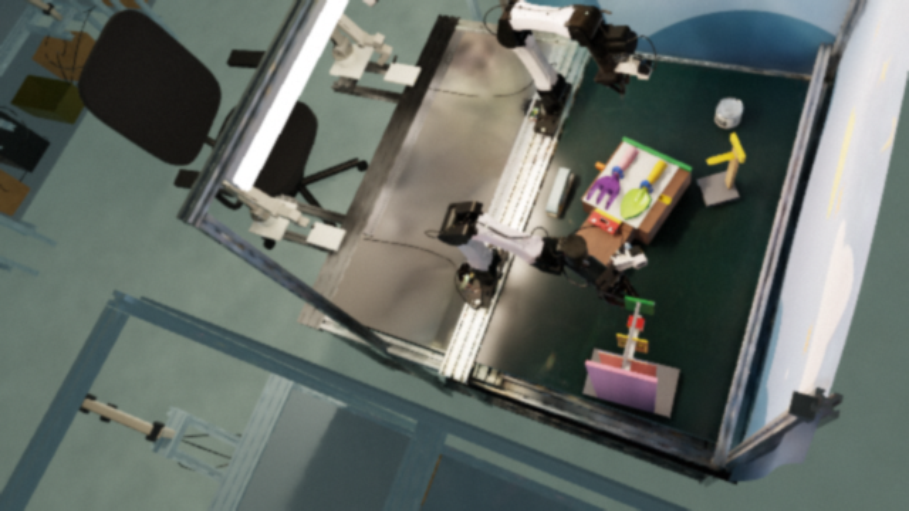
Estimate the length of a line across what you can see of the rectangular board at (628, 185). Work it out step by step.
Actual size: about 22.0 cm
Opposite edges: (610, 214), (650, 154)
Size in pixels = sqrt((650 - 610)^2 + (214 - 154)^2) = 72 px
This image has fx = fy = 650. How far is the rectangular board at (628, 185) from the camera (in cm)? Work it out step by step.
Depth = focal length * actual size / size in pixels = 650 * 22.0 / 72 = 198.6 cm
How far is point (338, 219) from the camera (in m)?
2.202
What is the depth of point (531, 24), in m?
1.729
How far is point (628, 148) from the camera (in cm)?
189.4
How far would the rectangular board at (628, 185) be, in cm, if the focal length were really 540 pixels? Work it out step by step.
Depth = focal length * actual size / size in pixels = 540 * 22.0 / 72 = 165.0 cm
